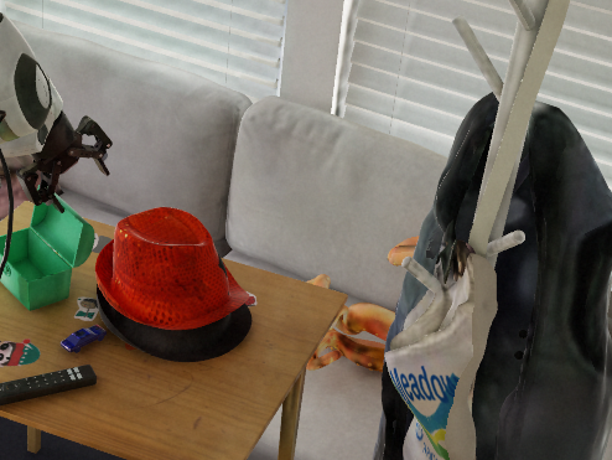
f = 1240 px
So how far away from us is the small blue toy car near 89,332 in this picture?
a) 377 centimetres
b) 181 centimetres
b
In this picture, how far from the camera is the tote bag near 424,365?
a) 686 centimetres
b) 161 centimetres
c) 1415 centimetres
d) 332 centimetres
b
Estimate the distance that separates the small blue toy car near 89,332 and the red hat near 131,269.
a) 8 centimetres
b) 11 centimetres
b
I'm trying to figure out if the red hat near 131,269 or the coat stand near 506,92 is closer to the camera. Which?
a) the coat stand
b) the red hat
a
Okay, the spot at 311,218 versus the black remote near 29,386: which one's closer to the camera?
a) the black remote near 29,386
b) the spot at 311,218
a
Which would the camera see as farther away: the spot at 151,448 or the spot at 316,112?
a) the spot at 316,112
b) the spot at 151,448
a
